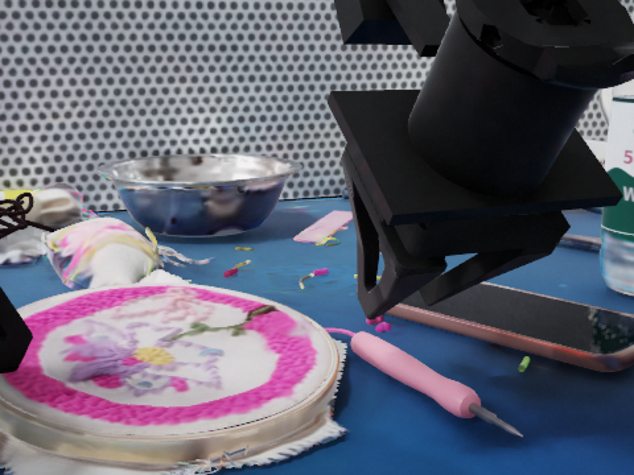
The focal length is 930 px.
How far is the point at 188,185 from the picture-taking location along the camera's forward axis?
71.6cm

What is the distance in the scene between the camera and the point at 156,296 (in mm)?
471

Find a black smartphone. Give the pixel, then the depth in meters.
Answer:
(522, 321), 0.500 meters

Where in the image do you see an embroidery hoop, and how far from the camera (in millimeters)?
(233, 391), 389 millimeters

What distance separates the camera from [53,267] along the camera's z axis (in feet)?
2.14

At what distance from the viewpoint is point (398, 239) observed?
357 mm

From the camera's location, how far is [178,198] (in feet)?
2.37

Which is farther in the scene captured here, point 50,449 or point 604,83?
point 50,449

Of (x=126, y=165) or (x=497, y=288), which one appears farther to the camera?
(x=126, y=165)

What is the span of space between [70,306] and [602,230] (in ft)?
1.09

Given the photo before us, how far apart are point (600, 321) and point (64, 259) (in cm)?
34.0

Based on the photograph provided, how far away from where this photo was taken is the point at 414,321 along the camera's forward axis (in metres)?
0.52

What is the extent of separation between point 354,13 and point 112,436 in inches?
7.89

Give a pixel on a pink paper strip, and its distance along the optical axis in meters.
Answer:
(322,230), 0.774 meters

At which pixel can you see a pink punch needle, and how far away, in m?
(457, 396), 0.387 m

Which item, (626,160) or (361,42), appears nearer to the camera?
(361,42)

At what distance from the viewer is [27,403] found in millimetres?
363

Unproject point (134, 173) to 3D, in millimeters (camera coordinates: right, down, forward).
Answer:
(-160, -56, 814)

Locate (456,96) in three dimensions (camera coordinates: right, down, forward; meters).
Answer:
(0.048, -0.049, 0.323)

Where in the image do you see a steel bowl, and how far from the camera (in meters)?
(214, 190), 0.721 meters

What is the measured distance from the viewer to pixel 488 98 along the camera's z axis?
1.031 ft

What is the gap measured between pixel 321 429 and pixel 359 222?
3.47 inches
